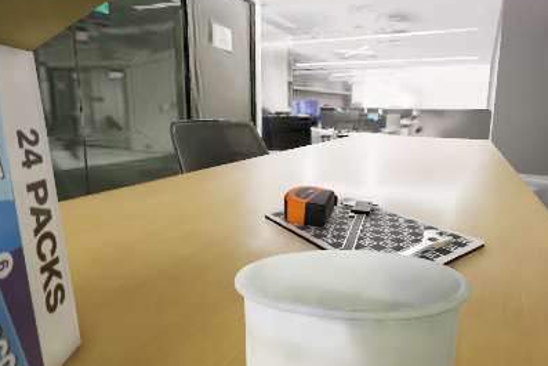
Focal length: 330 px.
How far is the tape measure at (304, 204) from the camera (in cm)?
57.9
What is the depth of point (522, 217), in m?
0.611
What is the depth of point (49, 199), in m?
0.242
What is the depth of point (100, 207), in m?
0.626
